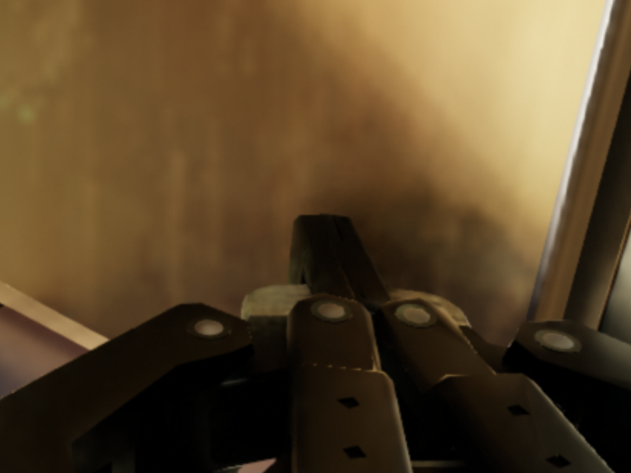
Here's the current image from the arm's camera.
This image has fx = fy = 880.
> How far is the point at (62, 358) from where the picture was taken?
263 millimetres.
> Which has more distance from the camera: the point at (573, 372) or the point at (524, 429)?
The point at (573, 372).
> Need depth of the point at (275, 393) from the camera.
123 millimetres.
> depth of the point at (487, 28)
151 millimetres.
